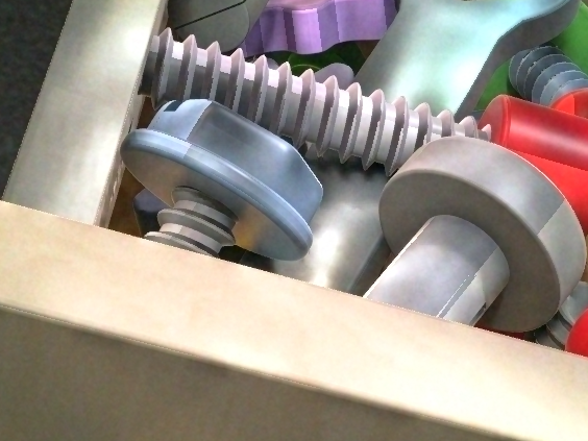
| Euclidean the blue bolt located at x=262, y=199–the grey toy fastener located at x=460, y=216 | 1.3 inches |
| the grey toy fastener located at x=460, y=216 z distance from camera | 9.2 inches |
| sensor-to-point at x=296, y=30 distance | 11.4 inches |
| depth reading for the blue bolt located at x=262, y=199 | 8.7 inches |
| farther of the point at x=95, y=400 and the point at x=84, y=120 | the point at x=84, y=120 |
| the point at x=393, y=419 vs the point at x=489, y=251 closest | the point at x=393, y=419 |
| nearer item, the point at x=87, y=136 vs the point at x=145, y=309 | the point at x=145, y=309 |
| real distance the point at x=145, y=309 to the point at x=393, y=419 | 1.0 inches |
